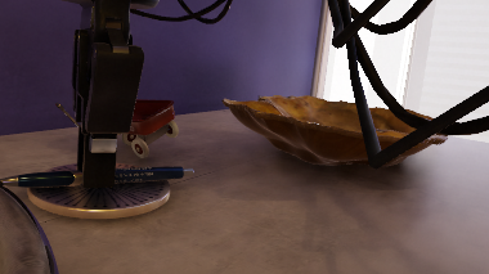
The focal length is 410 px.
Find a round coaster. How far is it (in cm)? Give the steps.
Pixel: (111, 202)
Opposite edges: (36, 205), (168, 197)
Size in the image = sqrt((168 - 36)^2 + (205 - 197)^2) = 132 px
Real size: about 8.9 cm
Depth = focal length * real size / size in the image = 410 * 8.9 / 132 = 27.6 cm
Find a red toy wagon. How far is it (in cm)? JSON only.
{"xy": [147, 129], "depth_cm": 39.2}
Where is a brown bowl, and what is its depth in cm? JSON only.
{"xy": [327, 139], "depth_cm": 36.0}
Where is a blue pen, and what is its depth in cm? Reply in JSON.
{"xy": [31, 179], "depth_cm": 28.5}
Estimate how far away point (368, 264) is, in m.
0.235
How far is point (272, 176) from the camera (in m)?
0.384
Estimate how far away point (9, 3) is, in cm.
46.5
